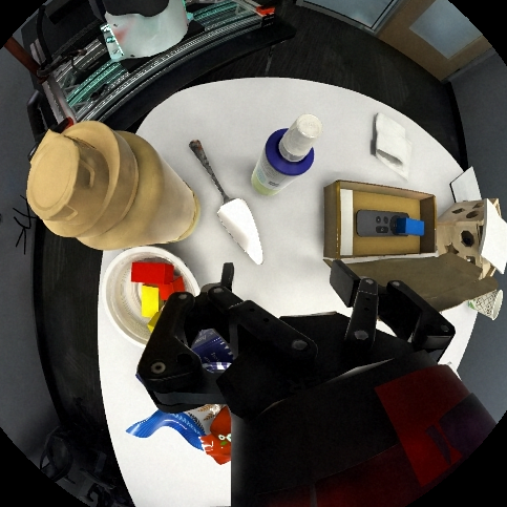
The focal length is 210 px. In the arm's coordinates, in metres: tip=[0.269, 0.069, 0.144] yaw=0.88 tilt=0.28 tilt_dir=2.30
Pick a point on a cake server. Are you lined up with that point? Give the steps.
Cake server: pixel (234, 222)
Where the gripper would land: (256, 250)
Error right in the image ≈ -0.033 m
Error up in the image ≈ 0.044 m
Image right, in the arm's axes = (cos(yaw), sin(yaw)) = (cos(0.88), sin(0.88)) = (0.637, 0.771)
Image up, in the arm's axes = (-sin(yaw), cos(yaw)) = (-0.771, 0.637)
Move = error right * image right + error up * image up = -0.033 * (0.637, 0.771) + 0.044 * (-0.771, 0.637) = (-0.055, 0.003) m
Goal = tip + move = (0.269, 0.069) + (-0.055, 0.003) = (0.214, 0.072) m
Length of the move = sqrt((-0.055)^2 + 0.003^2) = 0.055 m
Lined up (within 0.02 m)? 0.055 >= 0.02, so no
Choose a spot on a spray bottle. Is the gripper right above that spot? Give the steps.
Spray bottle: pixel (280, 163)
Where the gripper would land: (256, 250)
Error right in the image ≈ 0.008 m
Error up in the image ≈ 0.094 m
Image right, in the arm's axes = (cos(yaw), sin(yaw)) = (cos(0.88), sin(0.88)) = (0.637, 0.771)
Image up, in the arm's axes = (-sin(yaw), cos(yaw)) = (-0.771, 0.637)
Move = error right * image right + error up * image up = 0.008 * (0.637, 0.771) + 0.094 * (-0.771, 0.637) = (-0.067, 0.066) m
Goal = tip + move = (0.269, 0.069) + (-0.067, 0.066) = (0.202, 0.135) m
Length of the move = sqrt((-0.067)^2 + 0.066^2) = 0.094 m
Lined up (within 0.02 m)? 0.094 >= 0.02, so no
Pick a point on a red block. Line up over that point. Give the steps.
Red block: pixel (165, 275)
Where the gripper would land: (256, 250)
Error right in the image ≈ -0.128 m
Error up in the image ≈ -0.028 m
Image right, in the arm's axes = (cos(yaw), sin(yaw)) = (cos(0.88), sin(0.88)) = (0.637, 0.771)
Image up, in the arm's axes = (-sin(yaw), cos(yaw)) = (-0.771, 0.637)
Move = error right * image right + error up * image up = -0.128 * (0.637, 0.771) + (-0.028) * (-0.771, 0.637) = (-0.060, -0.117) m
Goal = tip + move = (0.269, 0.069) + (-0.060, -0.117) = (0.209, -0.048) m
Length of the move = sqrt((-0.060)^2 + (-0.117)^2) = 0.131 m
Already lined up (within 0.02 m)? 0.131 >= 0.02, so no
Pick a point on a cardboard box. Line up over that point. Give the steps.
Cardboard box: pixel (405, 246)
Where the gripper would land: (256, 250)
Error right in the image ≈ 0.313 m
Error up in the image ≈ 0.001 m
Image right, in the arm's axes = (cos(yaw), sin(yaw)) = (cos(0.88), sin(0.88)) = (0.637, 0.771)
Image up, in the arm's axes = (-sin(yaw), cos(yaw)) = (-0.771, 0.637)
Move = error right * image right + error up * image up = 0.313 * (0.637, 0.771) + 0.001 * (-0.771, 0.637) = (0.199, 0.242) m
Goal = tip + move = (0.269, 0.069) + (0.199, 0.242) = (0.468, 0.311) m
Length of the move = sqrt(0.199^2 + 0.242^2) = 0.313 m
Already lined up (within 0.02 m)? 0.313 >= 0.02, so no
